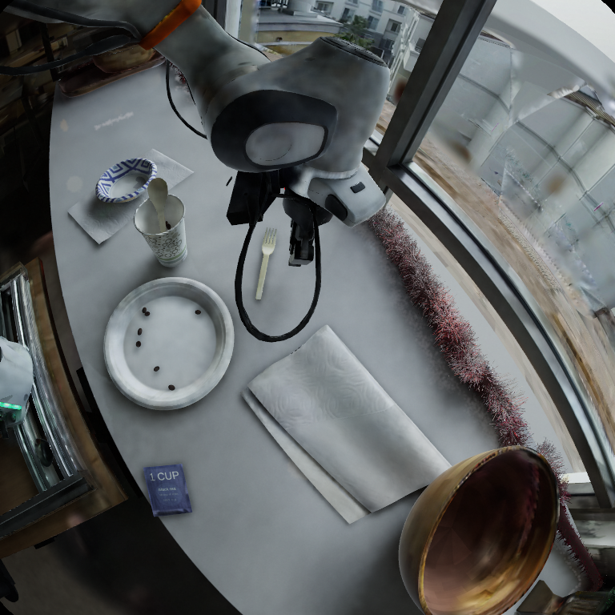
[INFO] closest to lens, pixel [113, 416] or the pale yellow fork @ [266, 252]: pixel [113, 416]
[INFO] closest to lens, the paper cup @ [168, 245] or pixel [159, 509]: pixel [159, 509]
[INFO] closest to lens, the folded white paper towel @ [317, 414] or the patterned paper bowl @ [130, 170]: the folded white paper towel
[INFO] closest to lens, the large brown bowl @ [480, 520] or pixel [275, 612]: pixel [275, 612]
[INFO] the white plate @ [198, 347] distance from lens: 18 inches
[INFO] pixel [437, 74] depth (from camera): 17 inches
